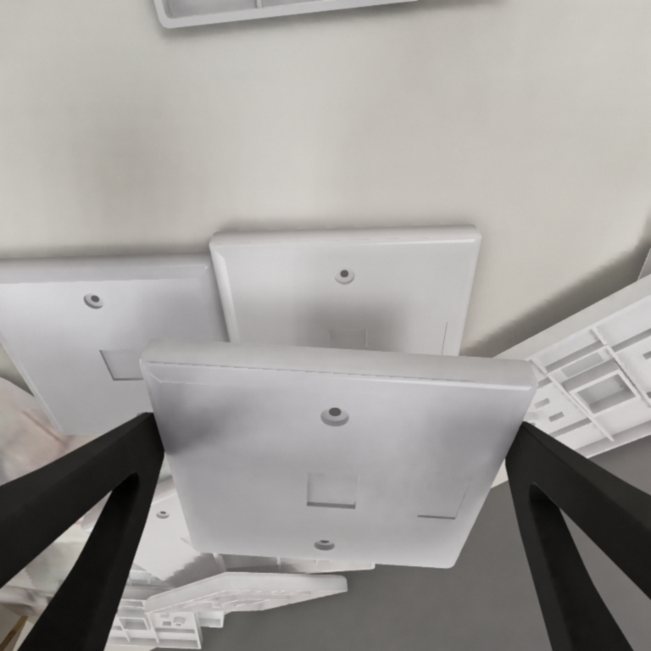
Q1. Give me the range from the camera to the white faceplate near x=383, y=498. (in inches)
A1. 5.0 in

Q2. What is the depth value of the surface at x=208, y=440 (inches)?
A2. 4.5 in

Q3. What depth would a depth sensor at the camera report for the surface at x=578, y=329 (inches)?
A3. 6.0 in

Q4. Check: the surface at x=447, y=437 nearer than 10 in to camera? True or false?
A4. true

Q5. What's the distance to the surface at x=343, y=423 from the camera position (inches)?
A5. 4.3 in

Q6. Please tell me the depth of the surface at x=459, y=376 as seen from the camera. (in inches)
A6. 3.9 in

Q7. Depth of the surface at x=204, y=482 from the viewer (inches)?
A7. 5.0 in

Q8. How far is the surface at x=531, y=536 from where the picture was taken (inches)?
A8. 4.0 in

